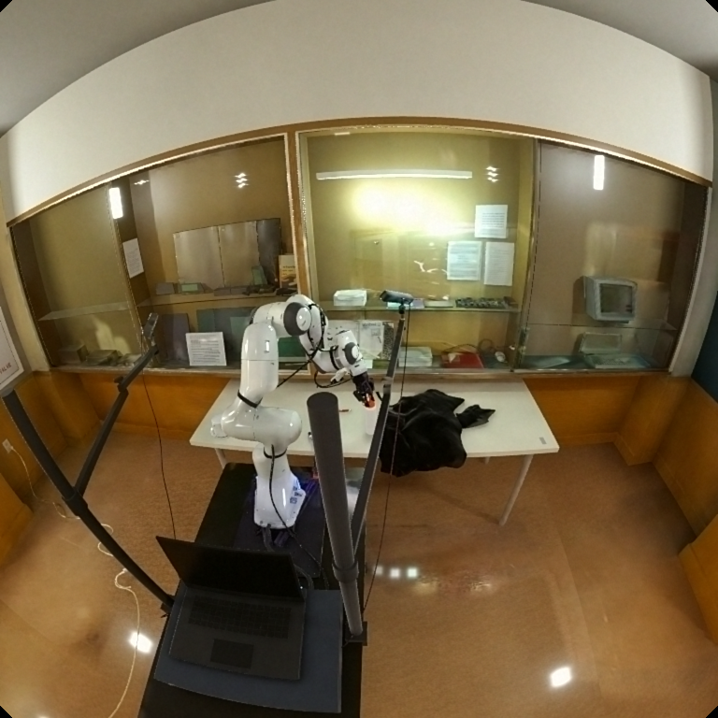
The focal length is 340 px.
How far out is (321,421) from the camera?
34.2 cm

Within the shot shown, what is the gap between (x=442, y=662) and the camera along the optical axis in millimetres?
1170

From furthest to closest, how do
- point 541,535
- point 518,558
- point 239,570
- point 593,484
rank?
point 593,484, point 541,535, point 518,558, point 239,570

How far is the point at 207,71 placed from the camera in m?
1.152

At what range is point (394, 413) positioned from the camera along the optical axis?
5.468ft

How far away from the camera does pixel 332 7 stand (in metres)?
0.981

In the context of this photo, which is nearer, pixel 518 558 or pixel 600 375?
pixel 518 558

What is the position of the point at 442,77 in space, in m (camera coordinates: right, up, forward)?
(0.372, 1.253, 1.137)

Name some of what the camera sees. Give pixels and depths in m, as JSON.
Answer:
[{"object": "laptop", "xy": [225, 600], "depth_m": 0.732}, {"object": "black cloth", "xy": [429, 410], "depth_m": 1.682}]

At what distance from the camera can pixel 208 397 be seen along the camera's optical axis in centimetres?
245.6

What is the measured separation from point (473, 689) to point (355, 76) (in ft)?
9.392

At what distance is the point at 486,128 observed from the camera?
48.58 inches

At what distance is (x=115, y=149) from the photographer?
4.380 feet

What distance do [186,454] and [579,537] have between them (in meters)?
2.999

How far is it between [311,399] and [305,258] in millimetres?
1384

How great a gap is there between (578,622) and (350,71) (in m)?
2.960

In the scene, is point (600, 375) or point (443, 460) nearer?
point (443, 460)

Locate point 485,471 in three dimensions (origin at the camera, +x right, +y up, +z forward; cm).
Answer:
(92.3, -82.1, 230.0)
